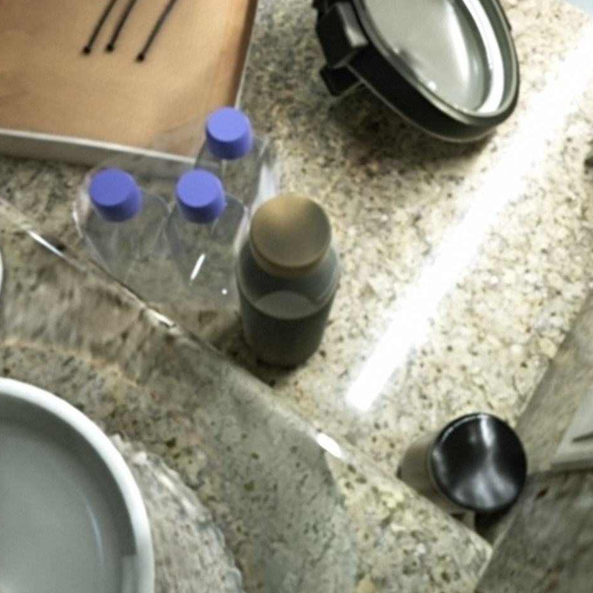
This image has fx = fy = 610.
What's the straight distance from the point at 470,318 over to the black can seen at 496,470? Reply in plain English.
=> Roughly 0.195 metres.
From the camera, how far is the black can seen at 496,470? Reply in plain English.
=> It's about 0.457 metres away.
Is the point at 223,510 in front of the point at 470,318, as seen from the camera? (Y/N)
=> Y.
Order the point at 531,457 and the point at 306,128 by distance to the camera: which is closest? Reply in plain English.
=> Should be the point at 531,457.
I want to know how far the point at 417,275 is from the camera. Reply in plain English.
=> 0.630 metres.
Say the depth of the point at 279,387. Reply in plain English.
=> Around 0.586 metres.
